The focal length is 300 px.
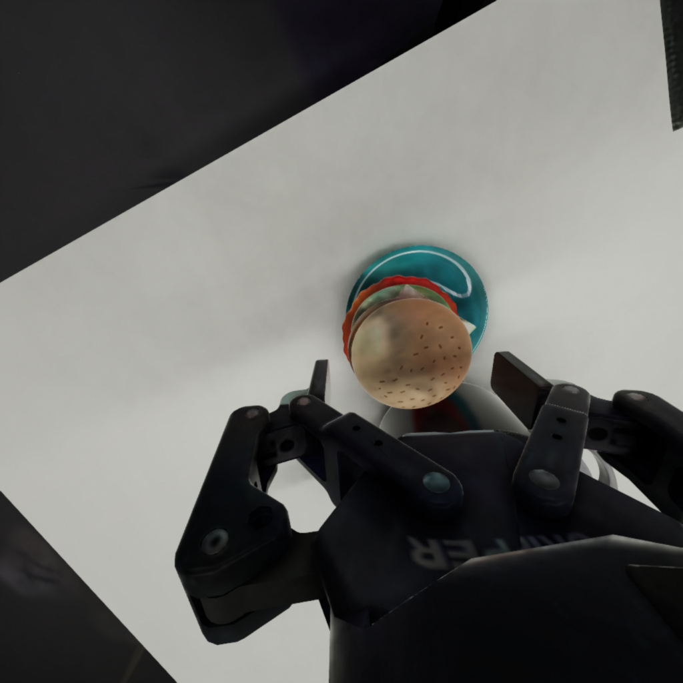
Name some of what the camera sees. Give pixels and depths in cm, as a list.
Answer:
- toy burger (425,368): 15.5 cm

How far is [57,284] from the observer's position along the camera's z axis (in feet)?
0.74

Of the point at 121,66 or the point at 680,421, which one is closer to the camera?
the point at 680,421

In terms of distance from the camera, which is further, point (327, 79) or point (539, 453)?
point (327, 79)

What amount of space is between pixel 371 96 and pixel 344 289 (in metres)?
0.12

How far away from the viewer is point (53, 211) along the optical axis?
0.97m

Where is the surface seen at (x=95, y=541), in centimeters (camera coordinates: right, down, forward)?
(-25.1, 20.5, 30.4)

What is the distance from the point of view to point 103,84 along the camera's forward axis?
862 mm

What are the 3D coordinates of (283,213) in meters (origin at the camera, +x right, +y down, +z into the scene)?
(-0.040, -0.088, 0.205)

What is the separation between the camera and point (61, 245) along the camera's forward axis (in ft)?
3.29

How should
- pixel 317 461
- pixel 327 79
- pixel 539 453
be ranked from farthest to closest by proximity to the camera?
pixel 327 79 > pixel 317 461 > pixel 539 453

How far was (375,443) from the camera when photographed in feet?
0.28

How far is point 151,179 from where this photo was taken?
36.64 inches

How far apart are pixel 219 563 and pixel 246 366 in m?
0.19

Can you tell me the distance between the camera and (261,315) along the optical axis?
0.23 metres

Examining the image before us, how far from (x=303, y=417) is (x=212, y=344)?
160 mm

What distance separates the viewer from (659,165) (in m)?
0.19

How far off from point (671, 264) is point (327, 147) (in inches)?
9.67
